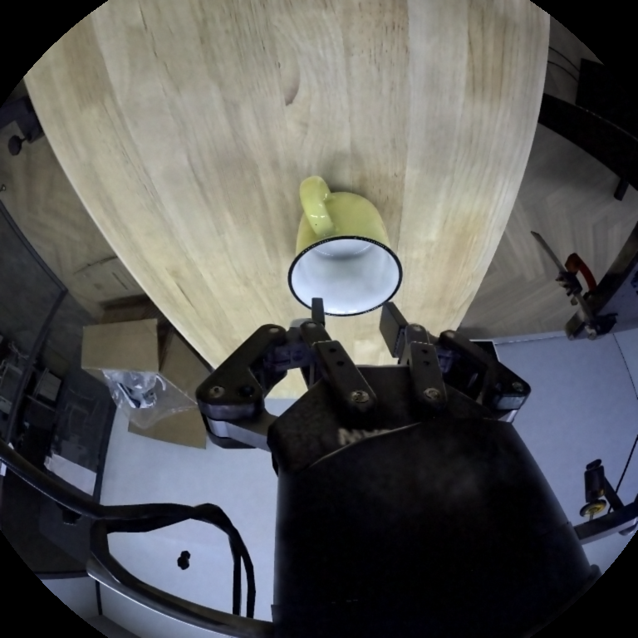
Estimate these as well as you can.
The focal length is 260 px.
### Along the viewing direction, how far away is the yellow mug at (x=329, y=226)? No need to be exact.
18 cm

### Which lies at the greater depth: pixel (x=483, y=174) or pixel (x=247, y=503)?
Pixel (x=247, y=503)

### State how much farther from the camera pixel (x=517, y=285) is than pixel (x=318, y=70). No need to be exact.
116 cm

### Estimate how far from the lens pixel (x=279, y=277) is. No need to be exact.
33 cm

